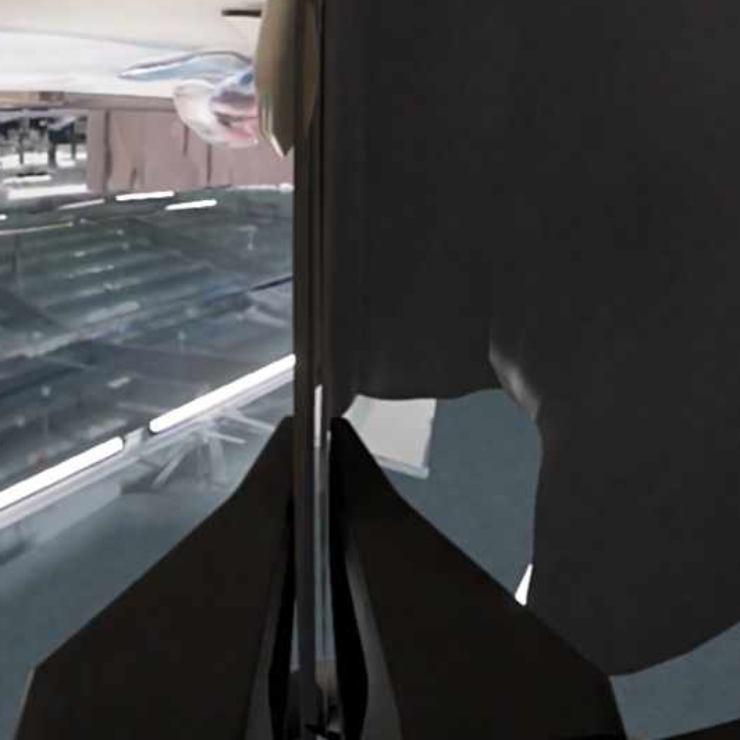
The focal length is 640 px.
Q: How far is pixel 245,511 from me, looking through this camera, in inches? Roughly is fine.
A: roughly 3 inches
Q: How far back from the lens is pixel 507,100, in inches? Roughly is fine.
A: roughly 8 inches
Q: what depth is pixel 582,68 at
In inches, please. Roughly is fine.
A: roughly 7 inches
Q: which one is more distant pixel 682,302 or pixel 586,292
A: pixel 586,292
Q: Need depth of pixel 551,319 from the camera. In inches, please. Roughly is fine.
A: roughly 8 inches
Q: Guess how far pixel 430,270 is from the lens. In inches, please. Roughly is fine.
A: roughly 9 inches
